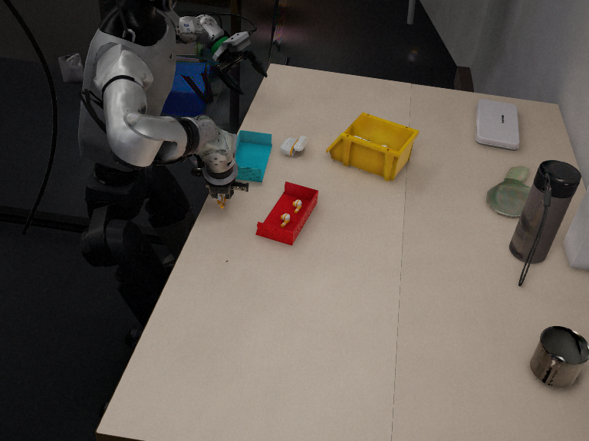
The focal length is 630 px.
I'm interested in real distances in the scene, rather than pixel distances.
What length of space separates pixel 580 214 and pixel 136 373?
84.2 centimetres

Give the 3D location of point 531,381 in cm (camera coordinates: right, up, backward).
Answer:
(36.9, -25.1, -98.6)

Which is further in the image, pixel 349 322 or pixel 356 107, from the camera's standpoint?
pixel 356 107

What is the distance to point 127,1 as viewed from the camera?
3.623ft

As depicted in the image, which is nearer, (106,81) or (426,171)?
(106,81)

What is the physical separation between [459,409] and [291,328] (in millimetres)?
287

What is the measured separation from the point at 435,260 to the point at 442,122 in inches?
20.98

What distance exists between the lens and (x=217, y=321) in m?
1.03

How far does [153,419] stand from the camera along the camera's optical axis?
88.5 centimetres

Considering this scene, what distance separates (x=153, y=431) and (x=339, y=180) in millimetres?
690

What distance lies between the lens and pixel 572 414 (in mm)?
944

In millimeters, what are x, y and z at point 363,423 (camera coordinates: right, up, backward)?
(99, -291, -905)

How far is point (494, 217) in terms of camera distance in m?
1.31

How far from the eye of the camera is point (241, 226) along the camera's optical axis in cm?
122.6

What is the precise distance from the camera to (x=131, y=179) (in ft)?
4.46

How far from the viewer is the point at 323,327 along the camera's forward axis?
3.415 ft

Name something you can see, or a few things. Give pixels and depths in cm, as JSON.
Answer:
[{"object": "hanging cable", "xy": [35, 45], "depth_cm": 83.5}, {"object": "white box", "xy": [503, 134], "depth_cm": 153.6}, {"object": "silver metal cup", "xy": [570, 355], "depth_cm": 100.6}, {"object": "red tray", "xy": [274, 220], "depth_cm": 124.4}, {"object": "grey water bottle", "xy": [533, 222], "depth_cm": 114.6}, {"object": "yellow bin", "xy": [350, 148], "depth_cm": 138.4}]

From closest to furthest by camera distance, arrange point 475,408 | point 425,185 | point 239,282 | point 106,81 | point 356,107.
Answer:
point 475,408
point 106,81
point 239,282
point 425,185
point 356,107
